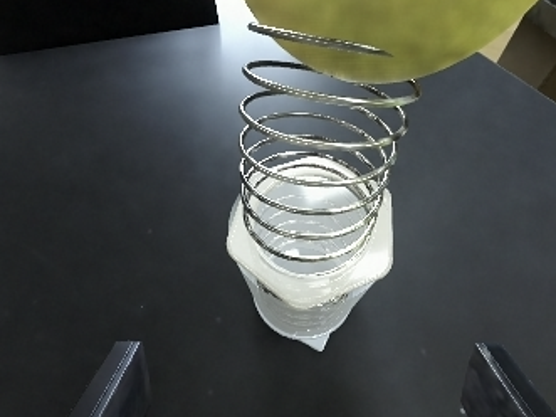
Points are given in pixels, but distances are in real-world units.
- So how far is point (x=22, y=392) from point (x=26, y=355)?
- 1.5cm
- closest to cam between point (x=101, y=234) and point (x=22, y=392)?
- point (x=22, y=392)
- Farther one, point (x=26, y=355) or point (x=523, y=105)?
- point (x=523, y=105)
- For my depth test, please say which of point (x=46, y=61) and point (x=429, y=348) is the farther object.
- point (x=46, y=61)
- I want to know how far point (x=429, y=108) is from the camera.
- 23.7cm
